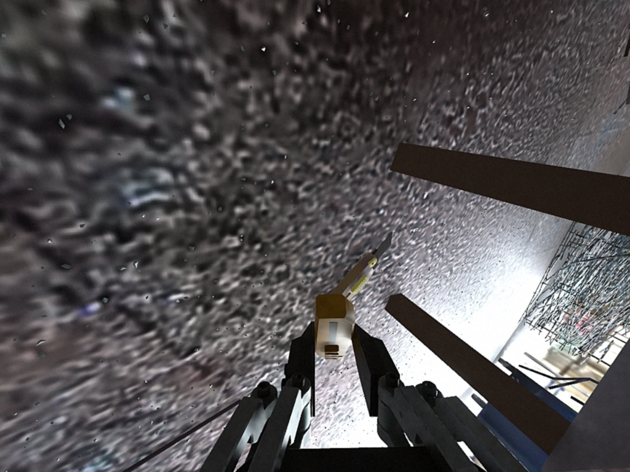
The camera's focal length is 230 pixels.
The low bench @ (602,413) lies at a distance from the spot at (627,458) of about nine centimetres.
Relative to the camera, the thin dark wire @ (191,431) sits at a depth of twenty-five centimetres.
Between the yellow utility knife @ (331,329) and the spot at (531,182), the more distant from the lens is the spot at (531,182).
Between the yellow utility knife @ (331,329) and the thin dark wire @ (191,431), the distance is twenty-five centimetres.
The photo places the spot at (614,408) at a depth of sixteen centimetres.
